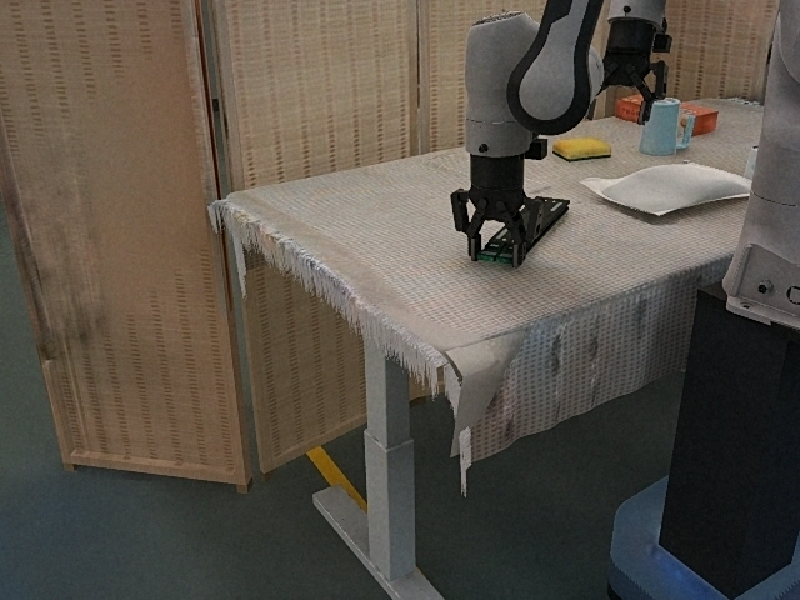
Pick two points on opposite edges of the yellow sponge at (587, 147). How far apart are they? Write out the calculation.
True size ≈ 11.6 cm
Edge pixels: (552, 152), (609, 145)
Size in the image = sqrt((609 - 552)^2 + (152 - 145)^2) = 57 px
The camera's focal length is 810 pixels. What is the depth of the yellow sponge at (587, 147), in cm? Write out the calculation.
Depth = focal length * true size / size in the image = 810 * 11.6 / 57 = 164.8 cm
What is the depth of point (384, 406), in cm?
139.4
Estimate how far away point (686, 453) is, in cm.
119.7
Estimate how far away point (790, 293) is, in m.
0.995
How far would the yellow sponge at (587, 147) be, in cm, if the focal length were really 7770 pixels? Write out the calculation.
Depth = focal length * true size / size in the image = 7770 * 11.6 / 57 = 1581.3 cm
